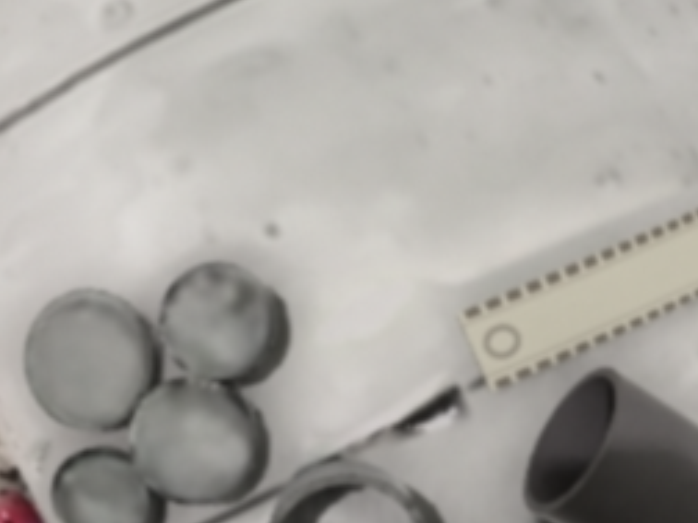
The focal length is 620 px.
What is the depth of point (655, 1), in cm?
11.9
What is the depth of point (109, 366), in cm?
11.2
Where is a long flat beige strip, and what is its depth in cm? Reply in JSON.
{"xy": [682, 247], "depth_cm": 11.5}
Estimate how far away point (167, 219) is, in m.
0.118
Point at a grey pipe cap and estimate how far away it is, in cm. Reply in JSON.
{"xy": [203, 455], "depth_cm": 11.0}
